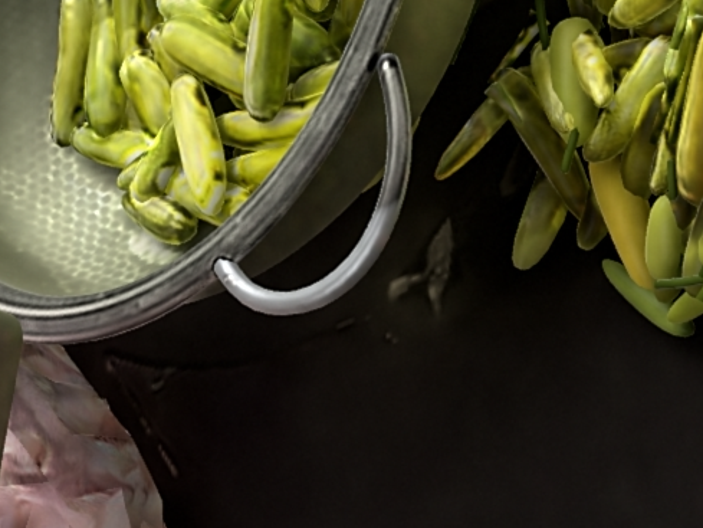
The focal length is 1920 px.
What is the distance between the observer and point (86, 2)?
623mm

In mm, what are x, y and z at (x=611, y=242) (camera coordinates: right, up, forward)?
(68, 6, 502)

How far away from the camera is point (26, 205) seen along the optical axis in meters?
0.606

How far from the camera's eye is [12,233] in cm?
59.6

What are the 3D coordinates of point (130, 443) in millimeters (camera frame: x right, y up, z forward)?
(-67, -54, 582)

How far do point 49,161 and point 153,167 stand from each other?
0.057 meters

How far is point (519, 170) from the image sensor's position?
0.526 m

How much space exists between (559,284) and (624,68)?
66mm

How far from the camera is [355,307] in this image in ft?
1.827

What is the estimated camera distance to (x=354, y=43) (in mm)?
457

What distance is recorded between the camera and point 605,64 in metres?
0.475

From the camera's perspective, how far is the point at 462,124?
54.3cm

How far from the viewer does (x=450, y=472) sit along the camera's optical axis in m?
0.524

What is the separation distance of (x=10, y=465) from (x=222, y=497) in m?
0.070

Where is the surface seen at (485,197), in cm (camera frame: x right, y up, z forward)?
(3.7, 1.8, 53.3)
